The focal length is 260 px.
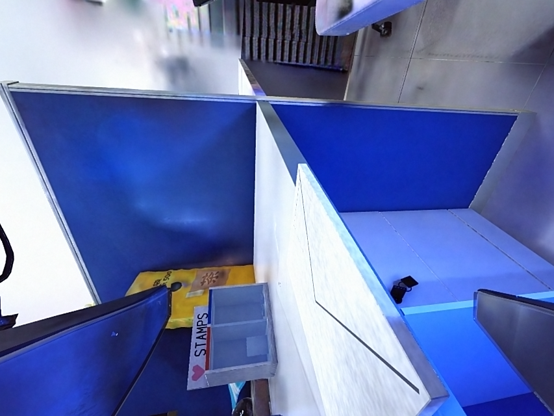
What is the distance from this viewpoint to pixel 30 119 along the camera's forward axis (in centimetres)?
49.9

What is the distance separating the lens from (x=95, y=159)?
0.55 m

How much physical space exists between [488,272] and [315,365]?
598mm

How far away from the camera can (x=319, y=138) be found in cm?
60.2

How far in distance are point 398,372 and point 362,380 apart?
2.9 centimetres

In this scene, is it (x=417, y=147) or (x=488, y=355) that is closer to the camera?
(x=488, y=355)

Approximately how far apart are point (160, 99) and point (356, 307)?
0.55 meters

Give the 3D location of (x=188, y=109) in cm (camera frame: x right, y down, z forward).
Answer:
(-17.8, -19.9, 52.9)

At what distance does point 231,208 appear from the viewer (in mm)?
668

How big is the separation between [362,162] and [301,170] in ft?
1.72

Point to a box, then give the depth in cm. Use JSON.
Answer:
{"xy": [238, 350], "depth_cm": 36.0}

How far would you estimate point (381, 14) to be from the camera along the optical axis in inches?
4.75

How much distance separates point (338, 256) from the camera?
11.9cm

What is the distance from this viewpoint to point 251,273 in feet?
2.43

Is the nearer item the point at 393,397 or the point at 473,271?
the point at 393,397

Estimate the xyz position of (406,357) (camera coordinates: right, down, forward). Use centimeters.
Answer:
(3.7, 4.3, 7.3)

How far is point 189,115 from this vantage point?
1.756 ft

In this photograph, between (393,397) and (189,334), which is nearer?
(393,397)
